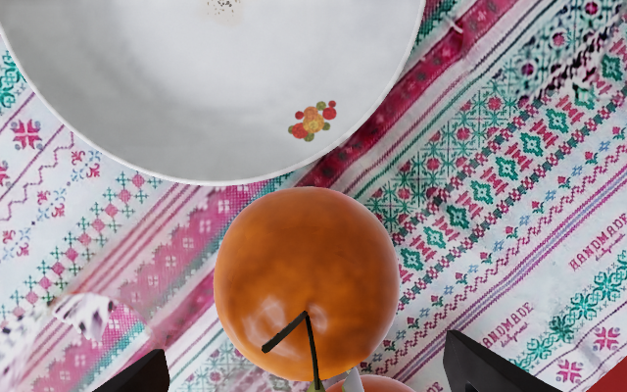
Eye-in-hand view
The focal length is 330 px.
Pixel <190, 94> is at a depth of 16.6 centimeters.
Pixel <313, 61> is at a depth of 16.5 centimeters.
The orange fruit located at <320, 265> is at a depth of 10.7 centimeters.
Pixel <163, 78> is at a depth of 16.5 centimeters.
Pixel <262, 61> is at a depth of 16.3 centimeters.
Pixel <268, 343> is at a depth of 7.3 centimeters.
